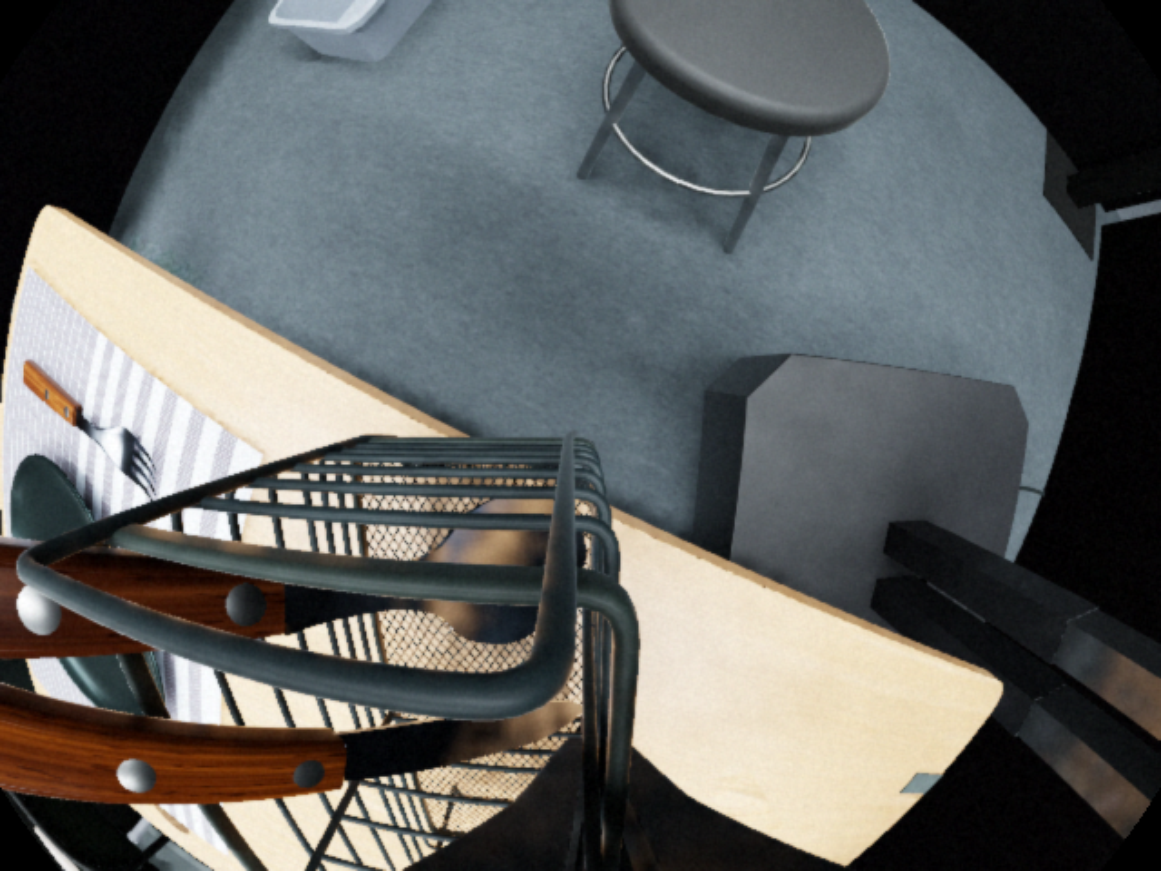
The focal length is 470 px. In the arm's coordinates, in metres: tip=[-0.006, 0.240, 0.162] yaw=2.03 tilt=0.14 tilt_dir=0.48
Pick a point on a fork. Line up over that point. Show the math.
Fork: pixel (126, 441)
Spot straight below the gripper: (586, 559)
Error right in the picture: about -0.245 m
Error up in the picture: about 0.046 m
Picture right, in the arm's axes = (cos(yaw), sin(yaw)) = (cos(2.03), sin(2.03)) = (-0.443, 0.896)
Picture up, in the arm's axes = (-sin(yaw), cos(yaw)) = (-0.896, -0.443)
Move = error right * picture right + error up * picture up = -0.245 * (-0.443, 0.896) + 0.046 * (-0.896, -0.443) = (0.067, -0.240) m
Target = tip + move = (-0.006, 0.240) + (0.067, -0.240) = (0.061, 0.000) m
Distance to move = sqrt(0.067^2 + (-0.240)^2) = 0.249 m
Lined up before moving (within 0.02 m)? 0.249 >= 0.02, so no
